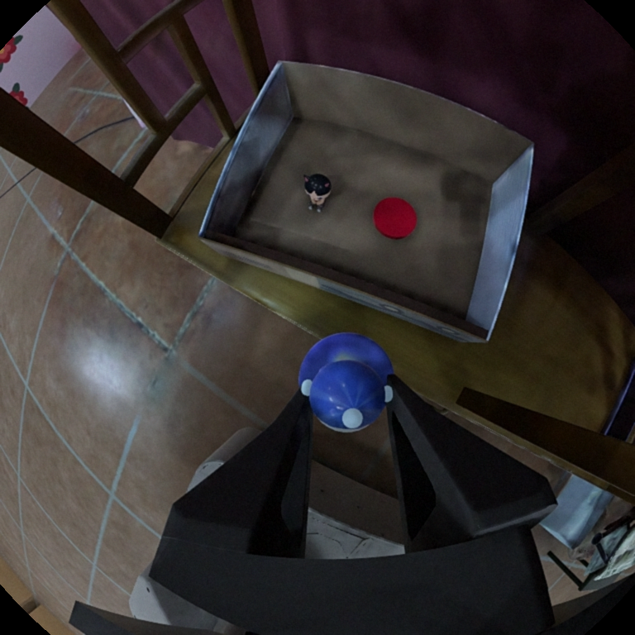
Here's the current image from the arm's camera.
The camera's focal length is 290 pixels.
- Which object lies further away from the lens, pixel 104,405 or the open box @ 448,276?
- Pixel 104,405
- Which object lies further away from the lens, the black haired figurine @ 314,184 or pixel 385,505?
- Pixel 385,505
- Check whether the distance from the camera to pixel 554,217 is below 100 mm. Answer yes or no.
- No
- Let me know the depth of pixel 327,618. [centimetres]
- About 2.7 cm
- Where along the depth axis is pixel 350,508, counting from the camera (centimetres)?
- About 43.7 cm
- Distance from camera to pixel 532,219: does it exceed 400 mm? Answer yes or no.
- No
